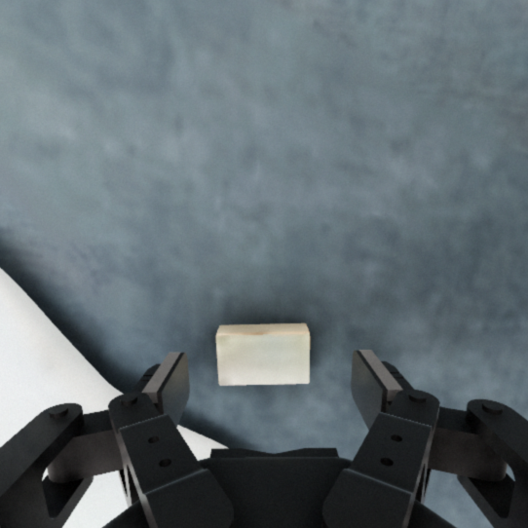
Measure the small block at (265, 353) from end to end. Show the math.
True span ≈ 4.0 cm
Edges: (217, 355), (309, 353)
Span in the image = √((309 - 217)² + (355 - 353)²) = 92 px
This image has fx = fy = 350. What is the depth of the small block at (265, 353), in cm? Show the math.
Depth = focal length × true span / span in the image = 350 × 4.0 / 92 = 15.2 cm
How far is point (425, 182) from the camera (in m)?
0.148
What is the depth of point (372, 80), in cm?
13.9
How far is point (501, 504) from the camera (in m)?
0.090
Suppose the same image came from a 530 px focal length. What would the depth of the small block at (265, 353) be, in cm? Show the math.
Depth = focal length × true span / span in the image = 530 × 4.0 / 92 = 23.0 cm
